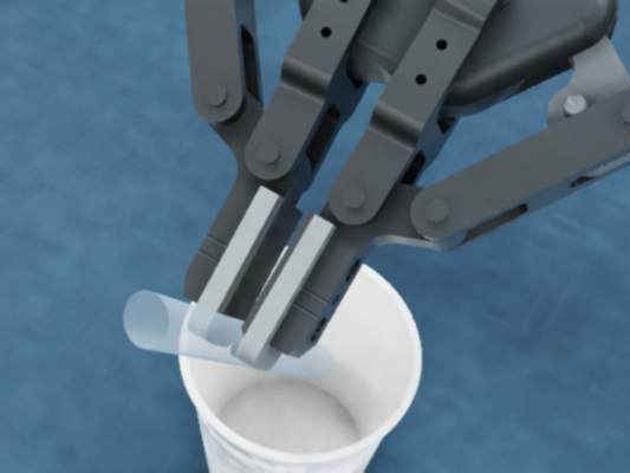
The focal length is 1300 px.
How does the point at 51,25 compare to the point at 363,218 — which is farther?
the point at 51,25

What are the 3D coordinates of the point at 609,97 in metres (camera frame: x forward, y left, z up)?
(0.286, -0.065, 0.030)

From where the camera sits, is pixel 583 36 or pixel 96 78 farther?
pixel 96 78

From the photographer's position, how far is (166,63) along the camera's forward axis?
55.5cm

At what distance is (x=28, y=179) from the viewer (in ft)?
1.697

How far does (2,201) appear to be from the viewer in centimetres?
51.1

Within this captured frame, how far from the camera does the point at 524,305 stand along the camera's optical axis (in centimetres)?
50.5

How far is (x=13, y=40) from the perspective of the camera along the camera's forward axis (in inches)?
21.85

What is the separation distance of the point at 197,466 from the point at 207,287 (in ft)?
0.576

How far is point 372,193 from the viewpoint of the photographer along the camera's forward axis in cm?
29.2

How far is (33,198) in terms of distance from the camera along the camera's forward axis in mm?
513

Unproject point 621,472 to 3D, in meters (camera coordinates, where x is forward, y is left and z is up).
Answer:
(0.470, -0.110, -0.085)

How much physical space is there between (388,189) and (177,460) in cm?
20.0

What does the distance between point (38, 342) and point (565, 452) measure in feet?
0.646

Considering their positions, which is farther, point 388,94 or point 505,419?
point 505,419

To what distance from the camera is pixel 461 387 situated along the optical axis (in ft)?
1.585

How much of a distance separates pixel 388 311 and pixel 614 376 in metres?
0.122
